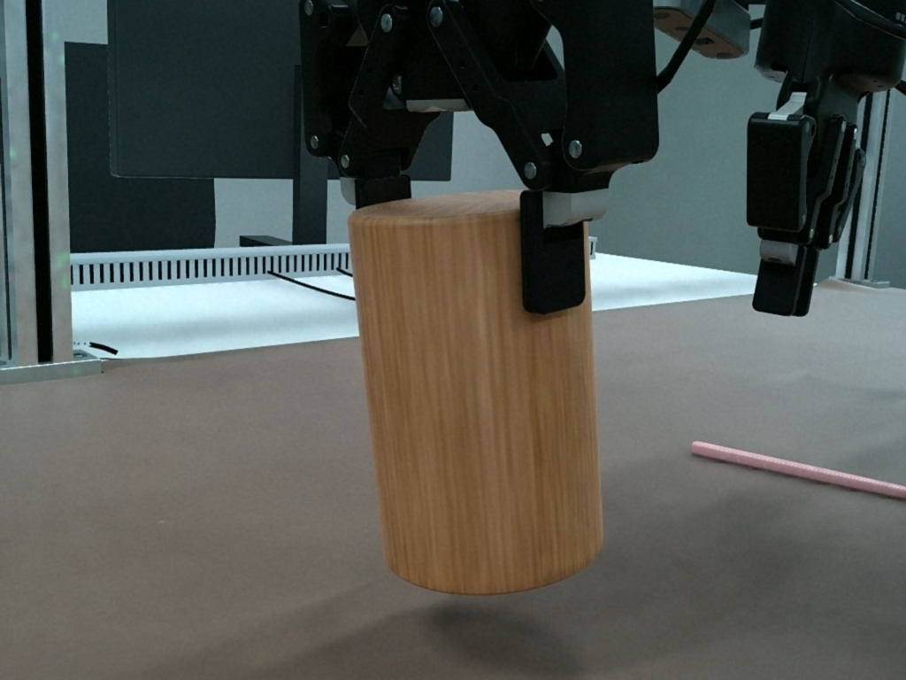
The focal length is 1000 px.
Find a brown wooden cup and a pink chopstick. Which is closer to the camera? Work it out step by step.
Brown wooden cup: at (476, 392), depth: about 31.5 cm
Pink chopstick: at (837, 478), depth: about 56.6 cm
Comparison: 31.5 < 56.6
Closer: brown wooden cup
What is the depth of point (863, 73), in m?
0.504
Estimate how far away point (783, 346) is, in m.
0.987
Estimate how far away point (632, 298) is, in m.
1.351
